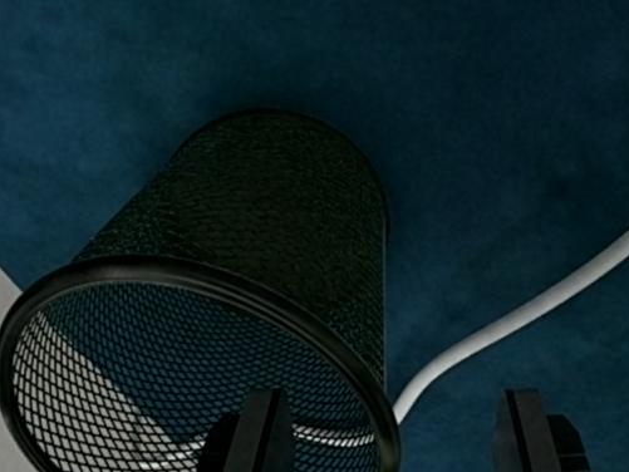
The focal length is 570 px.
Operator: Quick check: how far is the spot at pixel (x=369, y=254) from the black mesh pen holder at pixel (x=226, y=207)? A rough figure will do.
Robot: 4 cm
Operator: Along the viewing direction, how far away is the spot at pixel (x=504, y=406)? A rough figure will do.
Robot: 10 cm
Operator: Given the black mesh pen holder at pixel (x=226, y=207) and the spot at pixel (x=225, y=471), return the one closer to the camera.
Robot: The spot at pixel (x=225, y=471)
